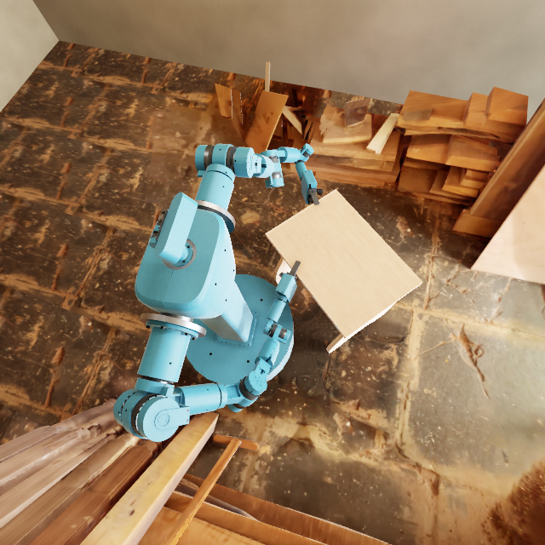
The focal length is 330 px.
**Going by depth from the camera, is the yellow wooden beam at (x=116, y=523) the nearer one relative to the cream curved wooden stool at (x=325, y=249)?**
Yes.

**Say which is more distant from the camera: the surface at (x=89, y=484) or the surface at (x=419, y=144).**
The surface at (x=419, y=144), it's more distant.

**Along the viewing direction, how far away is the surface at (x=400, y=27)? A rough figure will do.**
Its depth is about 2.0 m.

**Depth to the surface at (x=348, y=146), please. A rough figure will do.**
It's roughly 2.0 m from the lens.

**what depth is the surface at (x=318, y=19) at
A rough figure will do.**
The surface at (x=318, y=19) sits about 2.1 m away.

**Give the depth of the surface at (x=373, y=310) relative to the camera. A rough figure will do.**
Maybe 1.3 m.

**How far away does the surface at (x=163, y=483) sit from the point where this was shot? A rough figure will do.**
Estimated at 1.2 m.

